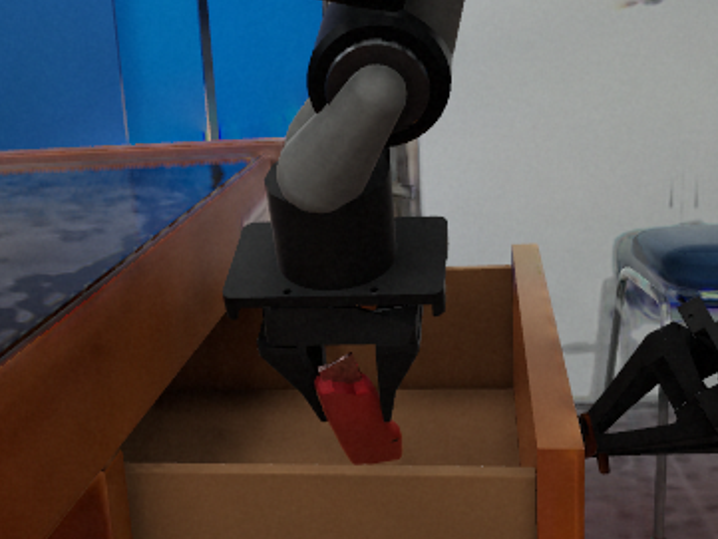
camera to the red utility knife located at (347, 394) distance pls
Answer in cm. Return JSON. -> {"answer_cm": 53.0}
How much is the distance from the spot at pixel (162, 414) to the red utility knife located at (347, 394), in cm? Return JSON. -> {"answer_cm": 27.9}
How far away does the spot at pixel (382, 201) sit from the point where this was shot, in cm? Return JSON. -> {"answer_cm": 48.4}
From where the camera is, is the spot at pixel (374, 217) the more distant one compared to the spot at pixel (162, 414)? Return JSON. -> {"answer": false}
From where this photo was taken, how far away is the spot at pixel (446, 390), in cm? Return JSON. -> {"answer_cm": 79.3}
Can you tell if the spot at pixel (551, 496) is closer to the camera than the spot at pixel (659, 364)? Return JSON. -> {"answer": true}
How far does the spot at pixel (440, 56) lie from the point of view of this shot, in cm? Return JSON. -> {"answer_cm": 43.1}
